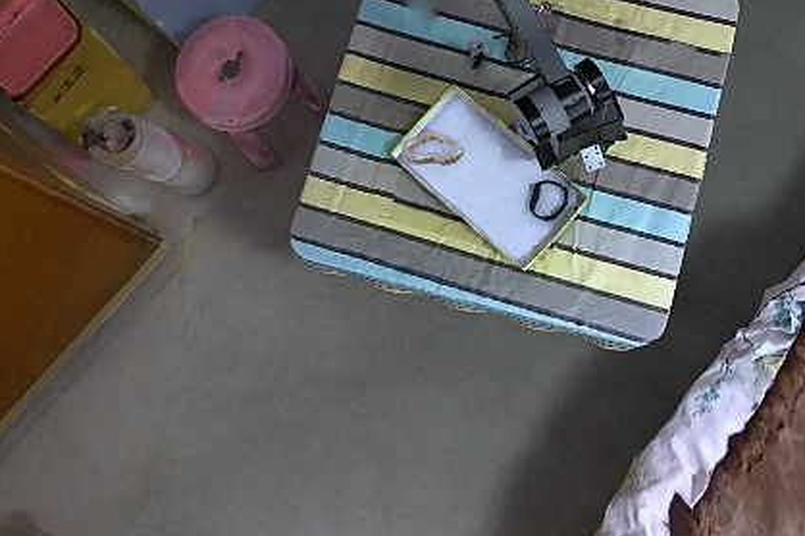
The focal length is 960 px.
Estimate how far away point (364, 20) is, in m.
1.584
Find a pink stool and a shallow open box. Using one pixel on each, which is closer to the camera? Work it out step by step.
Pink stool: at (233, 43), depth: about 188.2 cm
Shallow open box: at (488, 180), depth: about 151.9 cm
Depths: 151.9 < 188.2
Closer to the camera: shallow open box
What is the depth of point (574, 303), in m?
1.475
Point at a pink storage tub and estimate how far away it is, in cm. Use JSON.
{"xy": [43, 22], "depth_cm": 167.7}
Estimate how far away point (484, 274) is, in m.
1.491
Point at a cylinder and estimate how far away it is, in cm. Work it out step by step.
Position in the image: (106, 137)
Edge pixels: (84, 122), (179, 169)
Span in pixels = sqrt((179 - 84)^2 + (169 - 122)^2) = 106 px
Actual span: about 19.7 cm
Depth = focal length * actual span / span in pixels = 960 * 19.7 / 106 = 178.4 cm
